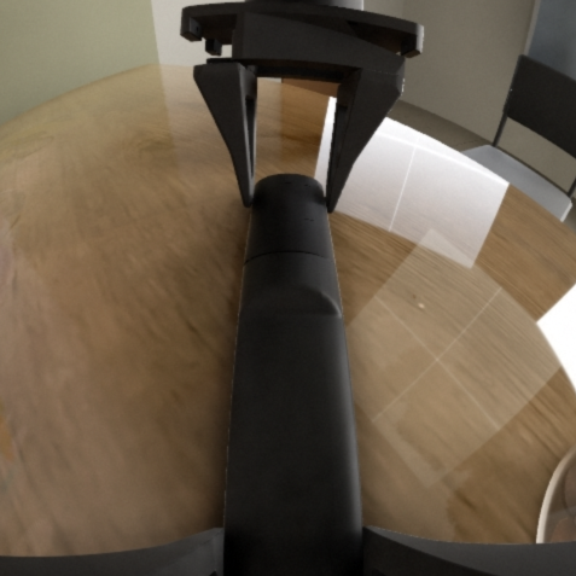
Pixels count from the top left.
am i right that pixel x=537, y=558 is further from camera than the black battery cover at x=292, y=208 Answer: no
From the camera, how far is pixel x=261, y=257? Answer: 13.1 cm
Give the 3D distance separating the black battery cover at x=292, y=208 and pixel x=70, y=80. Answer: 94.7 cm
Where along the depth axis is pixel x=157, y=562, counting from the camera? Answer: 3.3 cm
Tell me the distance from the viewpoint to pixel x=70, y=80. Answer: 61.9 cm
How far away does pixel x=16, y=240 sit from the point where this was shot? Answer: 17.0 cm
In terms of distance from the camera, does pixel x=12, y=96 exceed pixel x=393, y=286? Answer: yes
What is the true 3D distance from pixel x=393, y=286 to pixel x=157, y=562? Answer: 13.5 cm
